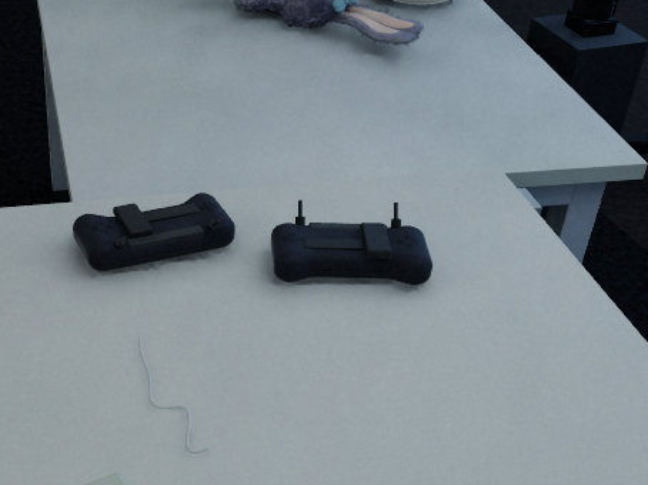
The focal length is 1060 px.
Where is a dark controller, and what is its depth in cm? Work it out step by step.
Location: (134, 231)
Edges: (78, 245), (228, 215)
Span in pixels = sqrt((228 - 78)^2 + (245 - 215)^2) = 153 px
Actual span ≈ 17.4 cm
Distance from the camera = focal length * actual span / span in pixels = 1060 * 17.4 / 153 = 120.5 cm
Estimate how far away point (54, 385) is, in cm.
103.0
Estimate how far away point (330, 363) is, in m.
1.07
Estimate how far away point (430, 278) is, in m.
1.20
